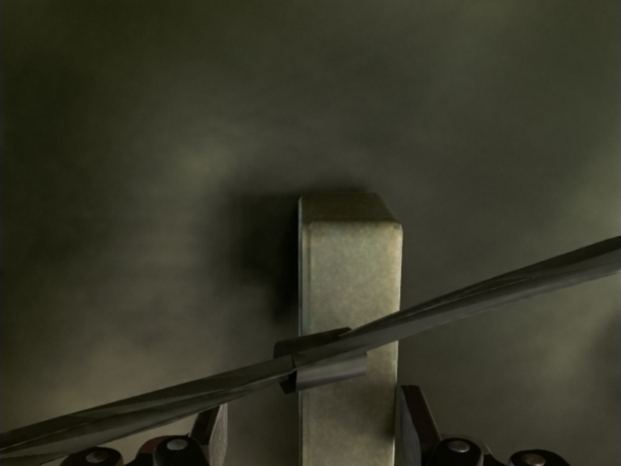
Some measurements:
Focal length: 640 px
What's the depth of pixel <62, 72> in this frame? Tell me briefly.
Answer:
Estimated at 23.7 centimetres.
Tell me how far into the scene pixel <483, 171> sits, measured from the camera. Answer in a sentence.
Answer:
It's roughly 24.2 centimetres from the lens.
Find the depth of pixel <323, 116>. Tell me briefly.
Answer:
23.9 centimetres.
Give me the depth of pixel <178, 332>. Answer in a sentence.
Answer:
That's 25.6 centimetres.
